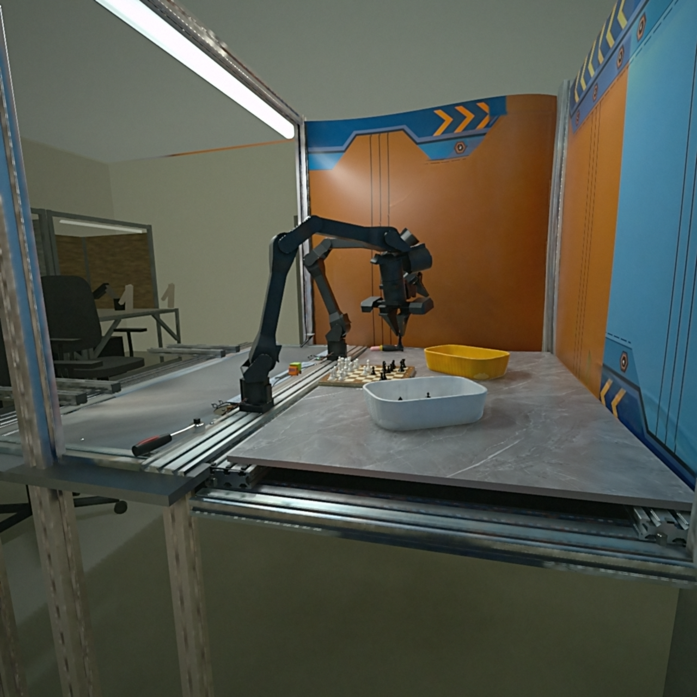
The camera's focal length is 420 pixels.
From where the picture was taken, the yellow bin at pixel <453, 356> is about 1.23 m away.
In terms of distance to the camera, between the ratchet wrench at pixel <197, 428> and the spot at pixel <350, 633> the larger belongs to the spot at pixel <350, 633>.
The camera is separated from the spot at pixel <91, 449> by 0.77 m.
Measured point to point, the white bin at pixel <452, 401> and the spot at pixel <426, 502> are 0.23 m apart.
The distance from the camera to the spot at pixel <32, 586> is 1.50 m.
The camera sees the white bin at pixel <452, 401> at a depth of 0.82 m.
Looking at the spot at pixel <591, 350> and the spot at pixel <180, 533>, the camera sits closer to the spot at pixel <180, 533>.
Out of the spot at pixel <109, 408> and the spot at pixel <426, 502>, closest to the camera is the spot at pixel <426, 502>.
